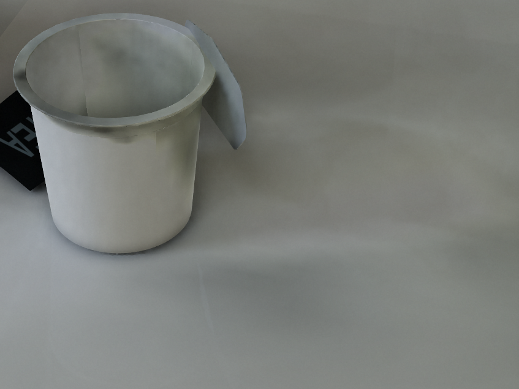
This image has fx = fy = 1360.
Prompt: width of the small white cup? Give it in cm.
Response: 5.4 centimeters.

